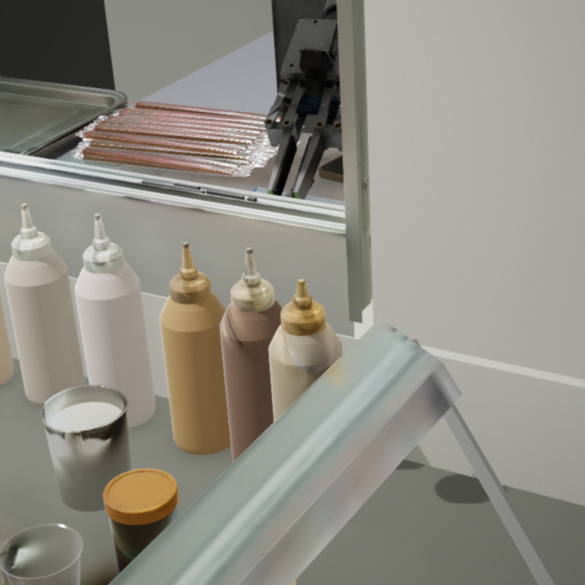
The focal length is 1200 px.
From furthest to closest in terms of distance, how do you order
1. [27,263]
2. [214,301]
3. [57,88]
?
1. [57,88]
2. [27,263]
3. [214,301]

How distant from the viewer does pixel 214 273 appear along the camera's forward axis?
3.354 ft

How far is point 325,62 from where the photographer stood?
1.182 meters

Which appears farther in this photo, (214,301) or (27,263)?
(27,263)

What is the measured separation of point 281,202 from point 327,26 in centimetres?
29.8

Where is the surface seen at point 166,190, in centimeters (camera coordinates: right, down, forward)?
(-11.2, -9.1, 106.5)

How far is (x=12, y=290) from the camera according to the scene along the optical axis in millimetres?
1058

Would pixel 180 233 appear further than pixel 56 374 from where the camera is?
No

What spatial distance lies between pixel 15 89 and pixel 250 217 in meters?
0.670

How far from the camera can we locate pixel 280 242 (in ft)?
3.194

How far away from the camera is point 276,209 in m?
1.014

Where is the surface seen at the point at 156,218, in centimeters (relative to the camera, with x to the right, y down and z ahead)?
(-11.6, -6.3, 102.7)

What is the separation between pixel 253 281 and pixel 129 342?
160mm

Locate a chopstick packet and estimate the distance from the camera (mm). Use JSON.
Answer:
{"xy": [141, 148], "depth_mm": 1292}

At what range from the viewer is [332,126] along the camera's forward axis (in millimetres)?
1166

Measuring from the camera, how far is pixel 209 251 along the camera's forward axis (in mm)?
1015

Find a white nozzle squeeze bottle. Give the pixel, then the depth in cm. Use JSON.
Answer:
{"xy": [46, 321], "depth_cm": 106.7}

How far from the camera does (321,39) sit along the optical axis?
48.48 inches

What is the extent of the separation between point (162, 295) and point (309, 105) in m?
0.270
